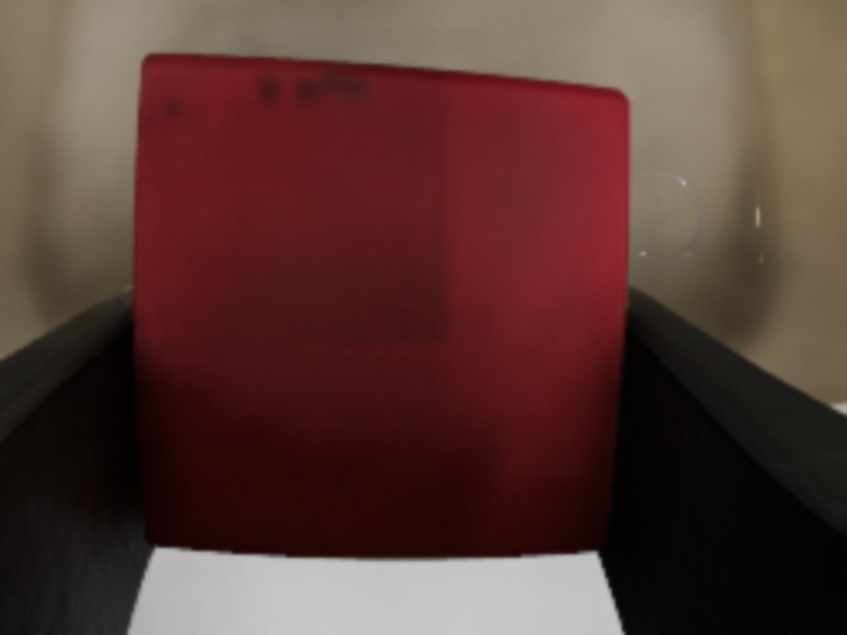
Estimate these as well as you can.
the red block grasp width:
0.048m
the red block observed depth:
0.065m
